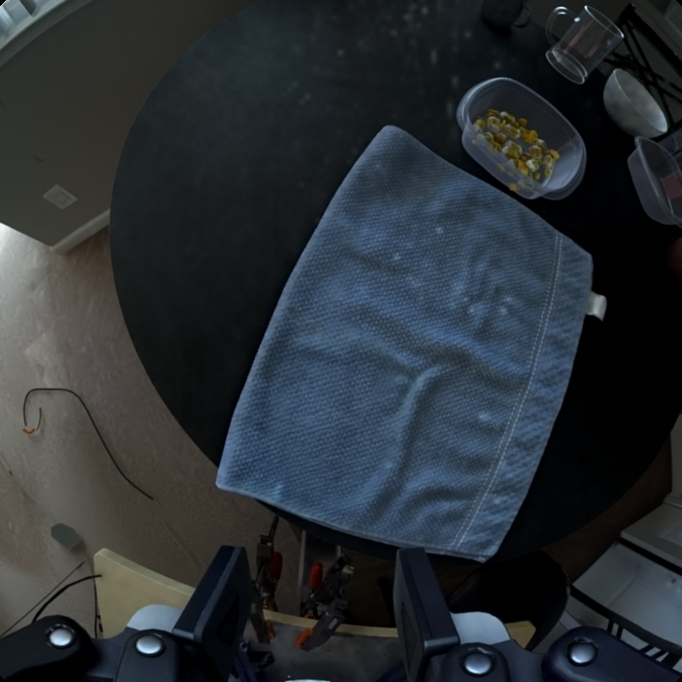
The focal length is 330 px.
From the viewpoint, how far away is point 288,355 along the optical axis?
0.31 meters

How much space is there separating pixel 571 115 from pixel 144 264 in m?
0.69

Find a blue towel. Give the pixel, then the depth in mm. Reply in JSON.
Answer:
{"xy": [395, 305], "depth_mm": 321}

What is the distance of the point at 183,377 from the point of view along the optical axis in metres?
0.31

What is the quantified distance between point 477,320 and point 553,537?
1.031ft

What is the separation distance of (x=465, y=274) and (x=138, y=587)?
577 mm

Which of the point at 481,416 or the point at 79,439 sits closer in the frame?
the point at 481,416

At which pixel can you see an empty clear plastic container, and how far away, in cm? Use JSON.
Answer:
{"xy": [653, 164], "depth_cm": 37.2}

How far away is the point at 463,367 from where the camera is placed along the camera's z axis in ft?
1.04

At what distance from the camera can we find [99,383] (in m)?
1.00

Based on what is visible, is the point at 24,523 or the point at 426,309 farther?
the point at 24,523

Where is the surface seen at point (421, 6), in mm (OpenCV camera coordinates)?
(154, -636, 381)

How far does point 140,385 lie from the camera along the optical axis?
1.01 meters

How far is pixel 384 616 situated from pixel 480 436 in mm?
1229

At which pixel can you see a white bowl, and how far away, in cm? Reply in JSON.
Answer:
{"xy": [639, 121], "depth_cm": 31.9}

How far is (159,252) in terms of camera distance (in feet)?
1.04

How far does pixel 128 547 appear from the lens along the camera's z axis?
959mm

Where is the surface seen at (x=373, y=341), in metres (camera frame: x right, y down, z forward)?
(0.032, 0.000, 0.317)

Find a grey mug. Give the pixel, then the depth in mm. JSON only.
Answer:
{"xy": [493, 14], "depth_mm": 359}

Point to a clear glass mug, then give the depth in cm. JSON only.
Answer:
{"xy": [573, 57], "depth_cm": 33.9}

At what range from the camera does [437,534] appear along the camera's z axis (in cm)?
30.4
